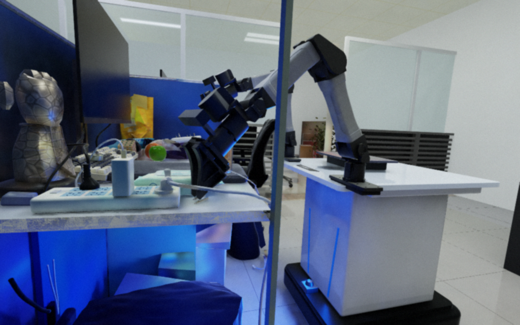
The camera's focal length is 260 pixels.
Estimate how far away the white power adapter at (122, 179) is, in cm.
52.0
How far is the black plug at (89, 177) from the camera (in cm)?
57.2
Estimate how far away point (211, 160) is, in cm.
55.5
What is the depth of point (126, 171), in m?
0.503
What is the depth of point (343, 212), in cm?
105.1
